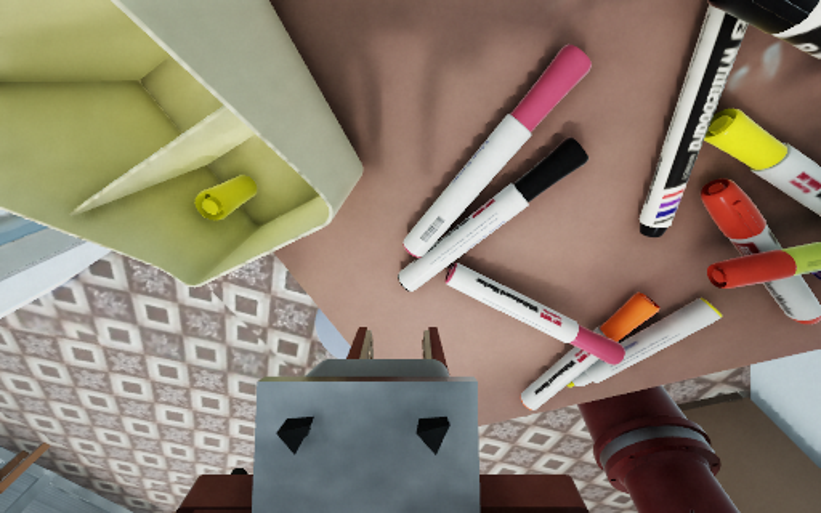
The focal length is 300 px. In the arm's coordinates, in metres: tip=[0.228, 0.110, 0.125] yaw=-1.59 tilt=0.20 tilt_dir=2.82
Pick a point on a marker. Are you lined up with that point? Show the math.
Marker: at (797, 185)
Where the gripper would land: (410, 250)
Offset right in the image: about 0.200 m
Offset up in the image: about 0.053 m
Image right, in the arm's axes = (cos(yaw), sin(yaw)) = (cos(-1.59), sin(-1.59)) = (-0.019, -1.000)
Image up, in the arm's axes = (-sin(yaw), cos(yaw)) = (1.000, -0.019)
Move = offset right * image right + offset up * image up = 0.200 * (-0.019, -1.000) + 0.053 * (1.000, -0.019) = (0.049, -0.201) m
Goal = tip + move = (0.228, 0.110) + (0.049, -0.201) = (0.277, -0.091) m
Length of the move = sqrt(0.049^2 + (-0.201)^2) = 0.207 m
Lined up (within 0.02 m)? 0.207 >= 0.02, so no
